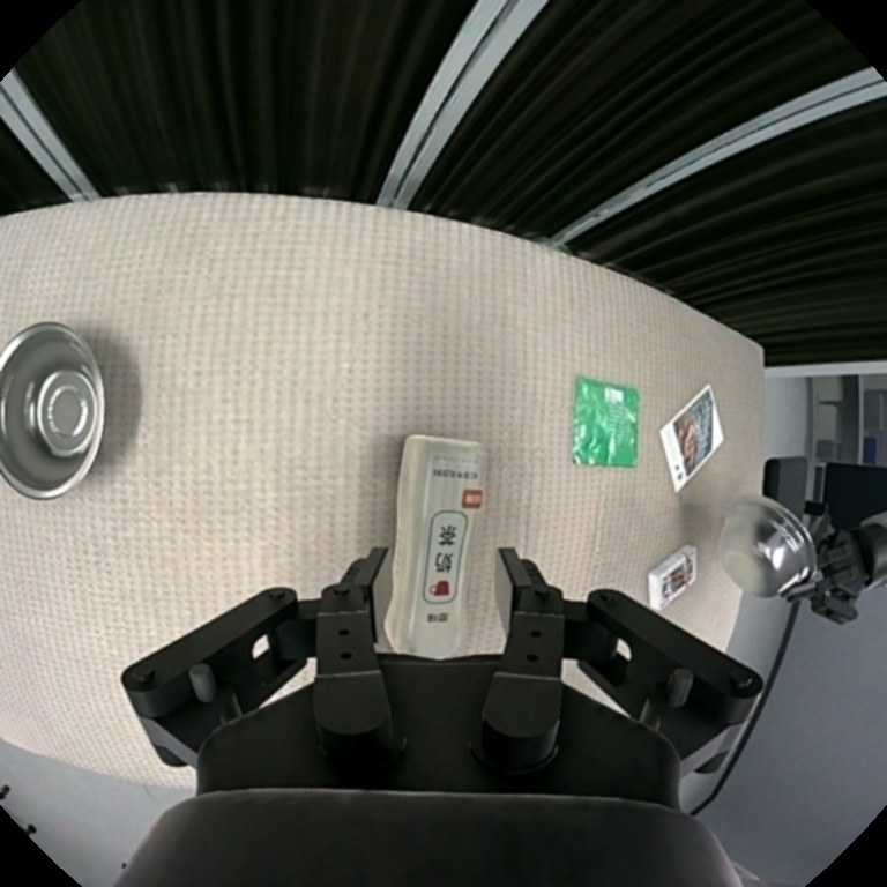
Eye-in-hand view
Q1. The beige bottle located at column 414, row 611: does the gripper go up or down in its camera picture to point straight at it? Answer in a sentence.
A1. Move down in the image.

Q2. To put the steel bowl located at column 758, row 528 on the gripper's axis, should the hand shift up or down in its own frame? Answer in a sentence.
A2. The gripper should go down.

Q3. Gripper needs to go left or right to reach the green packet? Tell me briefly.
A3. Going by the photo, right.

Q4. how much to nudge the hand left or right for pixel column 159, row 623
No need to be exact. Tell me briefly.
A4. About 24 centimetres to the left, I think.

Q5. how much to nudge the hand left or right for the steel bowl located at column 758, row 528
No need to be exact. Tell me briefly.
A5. 29 centimetres to the right or so.

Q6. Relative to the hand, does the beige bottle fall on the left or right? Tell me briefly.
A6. Left for the beige bottle.

